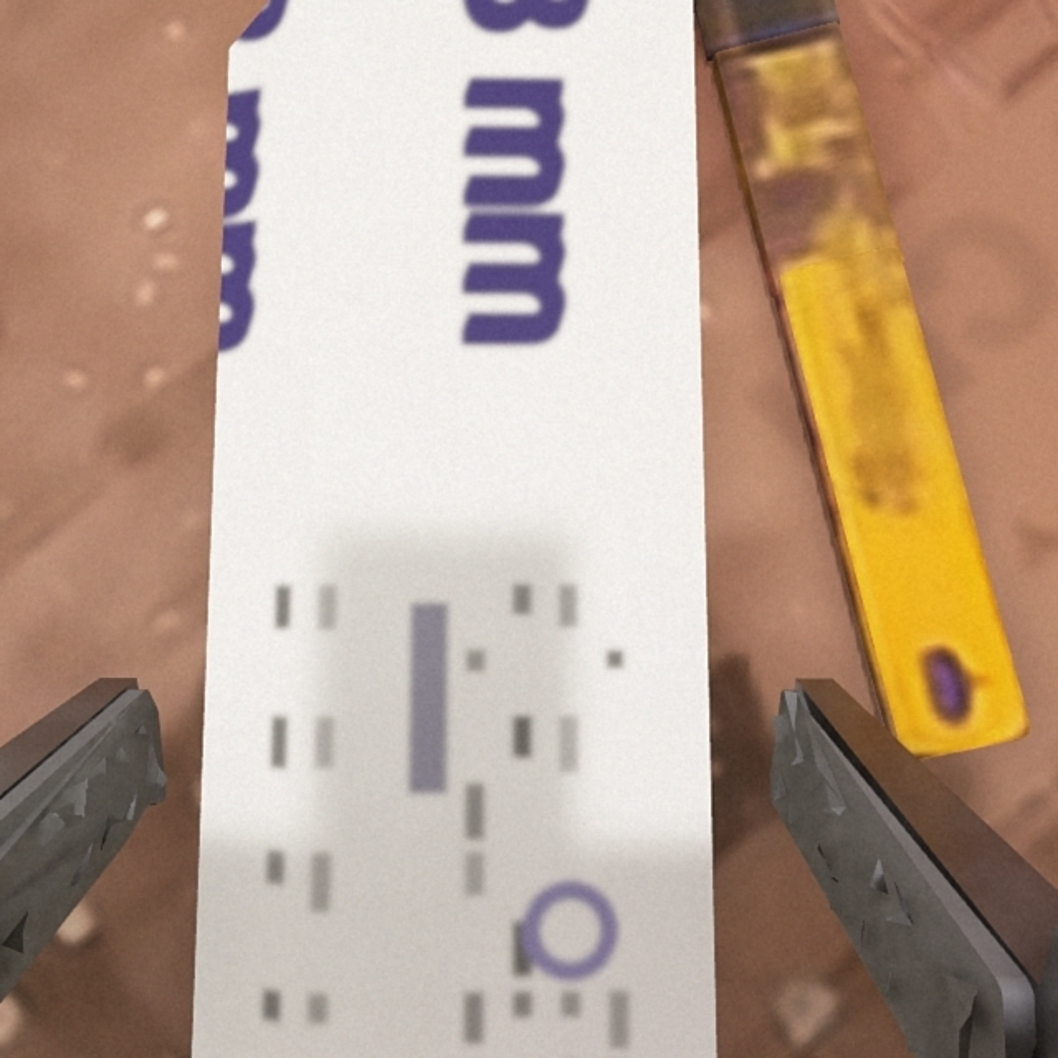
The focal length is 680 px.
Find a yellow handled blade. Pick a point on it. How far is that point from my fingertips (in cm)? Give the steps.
Where the fingertips would meet: pixel (467, 742), depth ≈ 8.1 cm
Yellow handled blade: pixel (926, 671), depth ≈ 10.6 cm
Ahead = object depth − fingertip depth = 10.6 − 8.1 = 2.5 cm
Right of the fingertips ≈ 6.9 cm
Down from the fingertips ≈ -0.3 cm
Distance = √(ahead² + right² + down²) = √(2.5² + 6.9² + (-0.3)²) = 7.3 cm
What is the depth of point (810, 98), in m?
0.12
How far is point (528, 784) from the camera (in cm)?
7.2
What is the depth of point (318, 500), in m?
0.07
